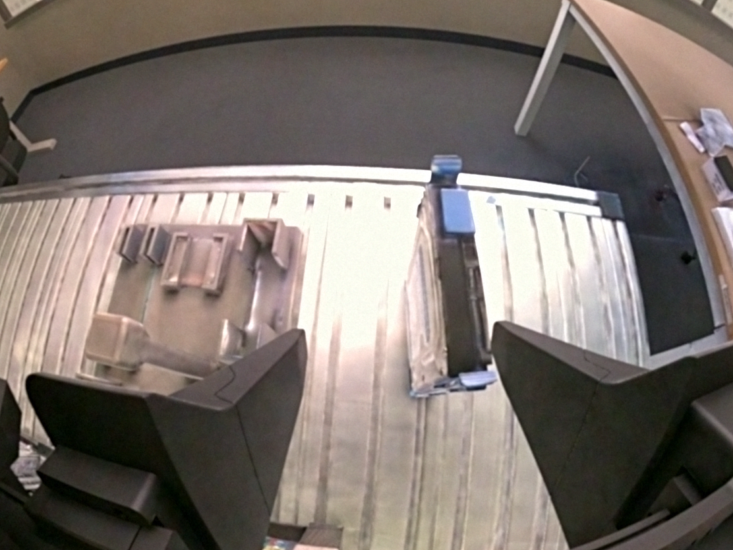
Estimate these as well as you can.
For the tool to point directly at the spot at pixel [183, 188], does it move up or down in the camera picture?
Up.

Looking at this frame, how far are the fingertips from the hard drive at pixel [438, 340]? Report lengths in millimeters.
About 60 mm.

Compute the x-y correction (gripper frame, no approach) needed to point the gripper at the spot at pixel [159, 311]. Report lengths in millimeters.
212 mm to the left and 80 mm down.

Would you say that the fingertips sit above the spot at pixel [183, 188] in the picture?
No.

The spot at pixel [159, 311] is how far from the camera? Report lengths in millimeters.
About 312 mm.

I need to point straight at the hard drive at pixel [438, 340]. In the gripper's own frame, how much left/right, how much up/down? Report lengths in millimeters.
25 mm to the right and 26 mm down.

